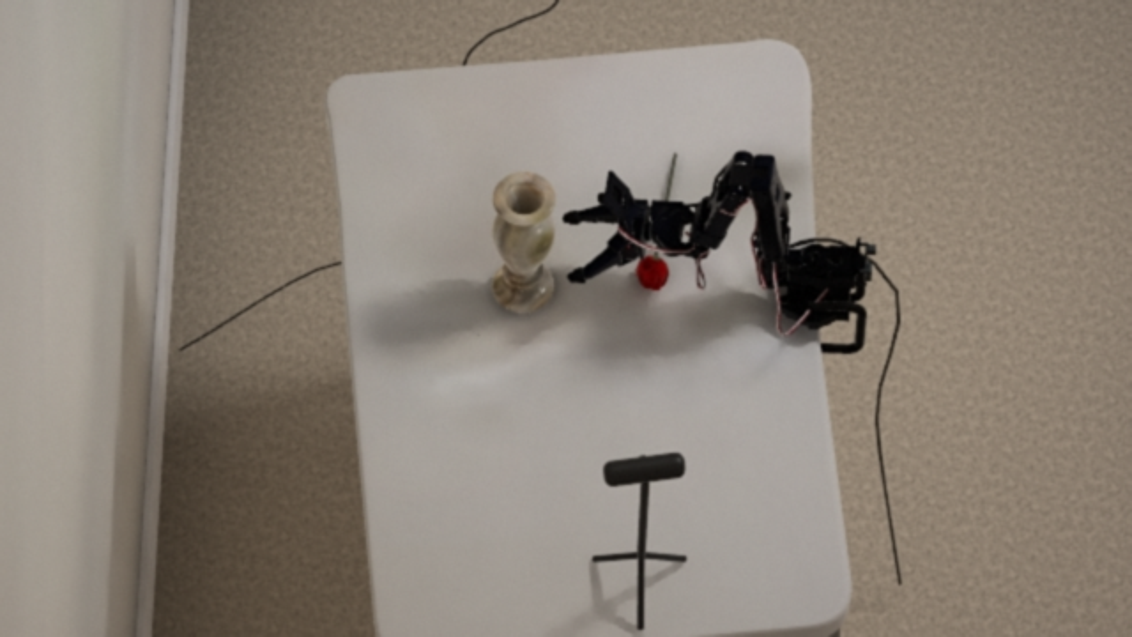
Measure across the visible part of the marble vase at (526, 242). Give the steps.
Actual span ~ 7.0 cm
Edge pixels: (493, 242), (553, 242)
Span in the image = 553 - 493 = 60 px
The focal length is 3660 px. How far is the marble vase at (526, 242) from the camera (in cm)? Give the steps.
Depth = focal length * actual span / span in the image = 3660 * 7.0 / 60 = 427.0 cm
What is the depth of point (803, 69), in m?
4.601
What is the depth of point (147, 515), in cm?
504.3
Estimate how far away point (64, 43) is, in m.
4.210
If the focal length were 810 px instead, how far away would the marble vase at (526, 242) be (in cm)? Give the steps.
Depth = focal length * actual span / span in the image = 810 * 7.0 / 60 = 94.5 cm
